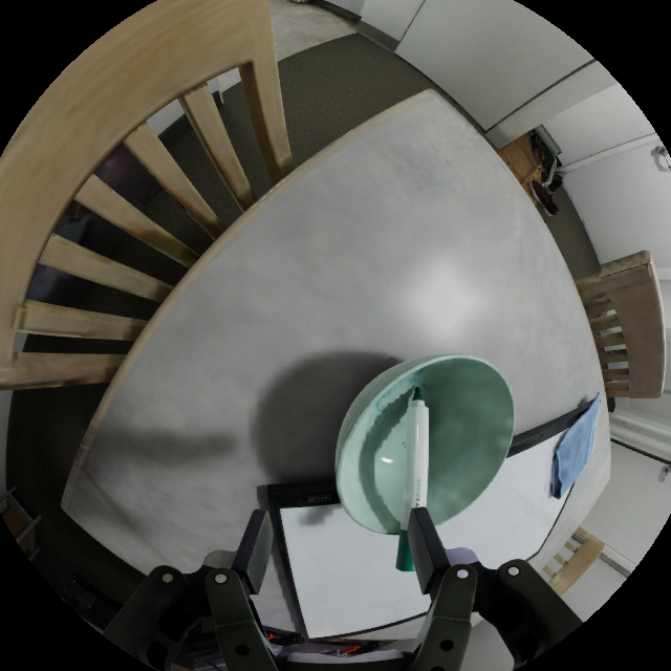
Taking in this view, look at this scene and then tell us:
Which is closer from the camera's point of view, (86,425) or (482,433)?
(482,433)

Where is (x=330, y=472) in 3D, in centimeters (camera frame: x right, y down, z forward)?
(-0.4, 12.8, 22.3)

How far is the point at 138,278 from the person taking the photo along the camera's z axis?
0.24m

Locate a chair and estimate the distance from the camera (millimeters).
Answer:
(614, 277), 222 millimeters

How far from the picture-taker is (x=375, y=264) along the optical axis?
0.696ft

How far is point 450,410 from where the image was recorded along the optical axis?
22.3cm

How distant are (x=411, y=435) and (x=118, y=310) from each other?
1.14 m

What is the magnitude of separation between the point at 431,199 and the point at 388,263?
84 mm

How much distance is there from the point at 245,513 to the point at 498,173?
1.550 ft

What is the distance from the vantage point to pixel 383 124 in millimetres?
200

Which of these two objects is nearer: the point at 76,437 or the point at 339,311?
the point at 339,311

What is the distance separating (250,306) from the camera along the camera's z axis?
0.644 feet

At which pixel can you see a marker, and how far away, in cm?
(417,440), 18.5 cm

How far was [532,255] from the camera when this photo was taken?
24.9 centimetres

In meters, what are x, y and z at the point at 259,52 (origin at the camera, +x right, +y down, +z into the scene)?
(-0.066, -0.244, 0.123)

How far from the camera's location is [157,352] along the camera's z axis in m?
0.18

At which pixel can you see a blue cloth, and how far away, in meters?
(579,434), 0.272 meters

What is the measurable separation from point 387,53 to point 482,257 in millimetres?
1734

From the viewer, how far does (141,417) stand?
0.18m
